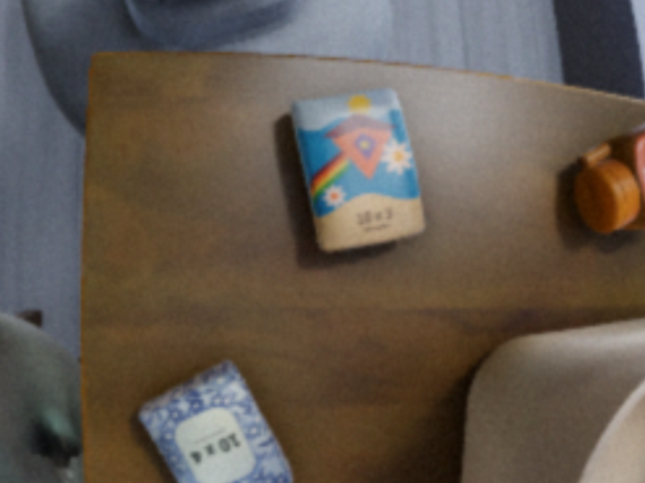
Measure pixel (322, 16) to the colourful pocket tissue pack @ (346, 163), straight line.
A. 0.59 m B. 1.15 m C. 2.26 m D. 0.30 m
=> A. 0.59 m
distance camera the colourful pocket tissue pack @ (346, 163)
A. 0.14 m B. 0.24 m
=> B. 0.24 m
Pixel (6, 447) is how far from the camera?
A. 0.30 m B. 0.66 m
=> A. 0.30 m
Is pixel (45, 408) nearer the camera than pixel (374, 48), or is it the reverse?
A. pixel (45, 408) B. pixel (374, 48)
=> A. pixel (45, 408)
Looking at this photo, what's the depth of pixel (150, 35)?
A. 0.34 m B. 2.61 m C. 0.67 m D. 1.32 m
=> C. 0.67 m
